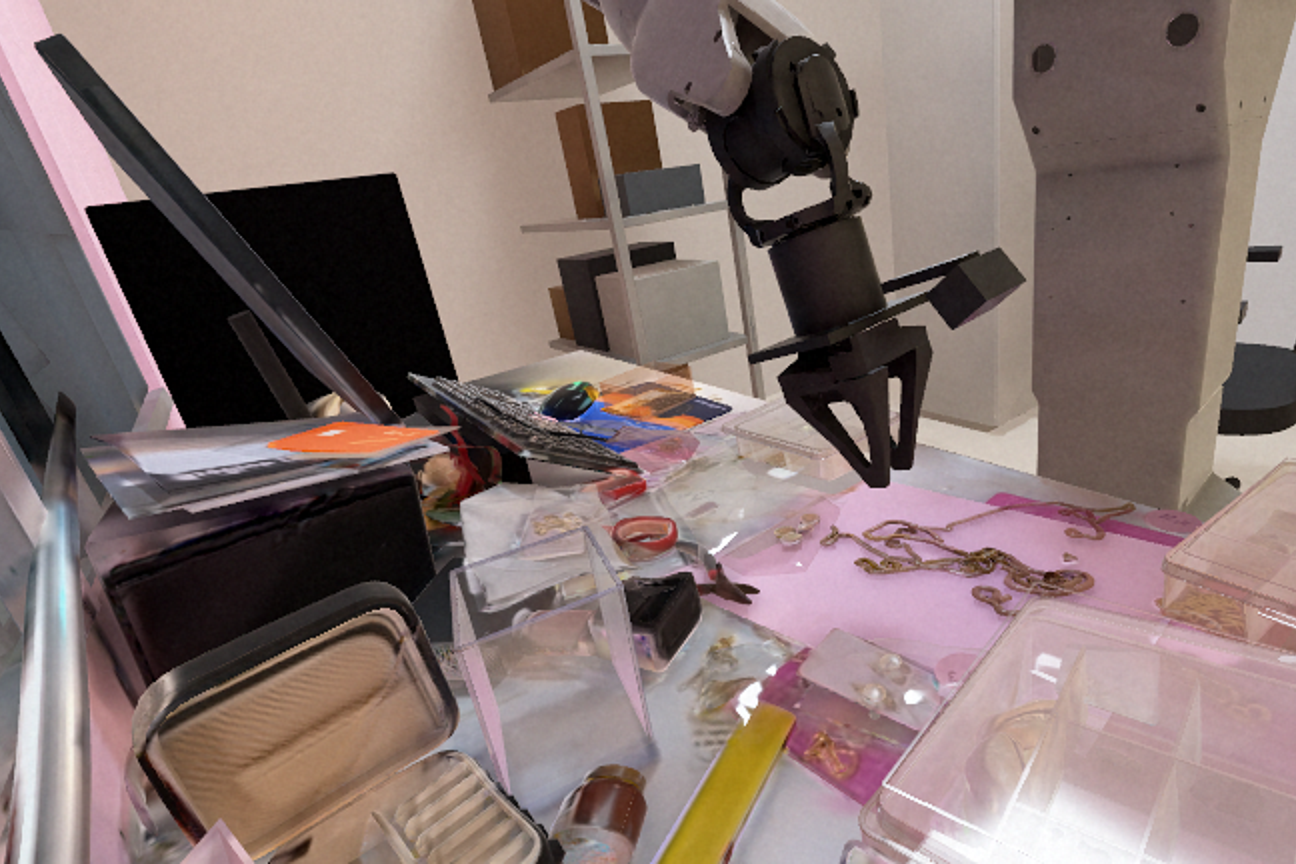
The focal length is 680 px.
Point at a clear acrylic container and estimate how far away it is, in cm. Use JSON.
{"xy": [573, 717], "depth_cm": 33.9}
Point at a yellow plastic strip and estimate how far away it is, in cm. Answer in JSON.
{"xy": [725, 803], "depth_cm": 31.7}
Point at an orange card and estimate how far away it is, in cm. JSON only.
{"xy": [311, 441], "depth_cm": 46.2}
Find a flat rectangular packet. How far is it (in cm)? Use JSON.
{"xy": [219, 455], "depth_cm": 43.1}
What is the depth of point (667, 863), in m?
0.294
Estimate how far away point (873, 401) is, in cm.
36.8
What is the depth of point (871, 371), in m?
0.367
